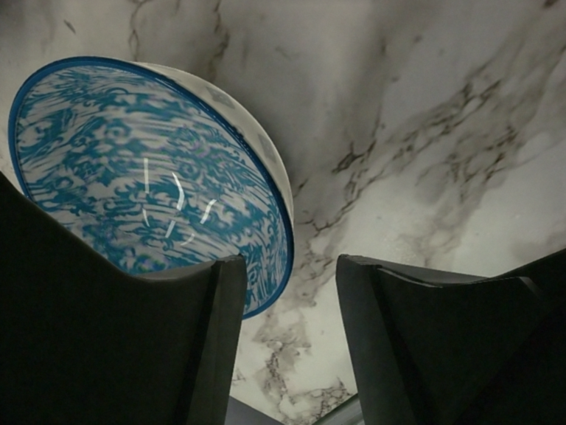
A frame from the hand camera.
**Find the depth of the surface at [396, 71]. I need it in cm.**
Approx. 13 cm

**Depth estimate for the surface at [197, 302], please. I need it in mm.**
Approx. 67 mm

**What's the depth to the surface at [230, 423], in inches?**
Approx. 14 in

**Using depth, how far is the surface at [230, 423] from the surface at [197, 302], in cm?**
Approx. 37 cm

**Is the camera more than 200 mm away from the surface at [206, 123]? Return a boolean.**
False

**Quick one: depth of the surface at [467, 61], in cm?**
Approx. 12 cm

